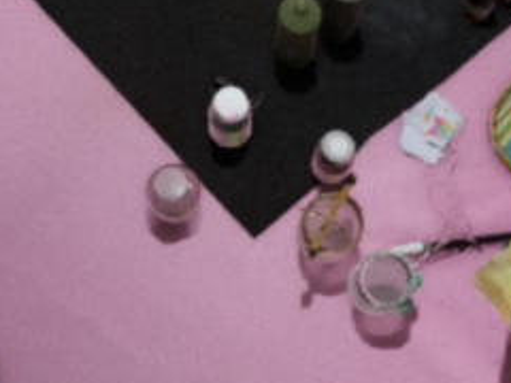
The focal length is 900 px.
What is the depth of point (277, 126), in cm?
84.5
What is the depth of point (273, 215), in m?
0.824
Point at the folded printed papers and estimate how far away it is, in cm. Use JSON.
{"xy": [426, 139], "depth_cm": 86.0}
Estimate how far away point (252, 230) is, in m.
0.818
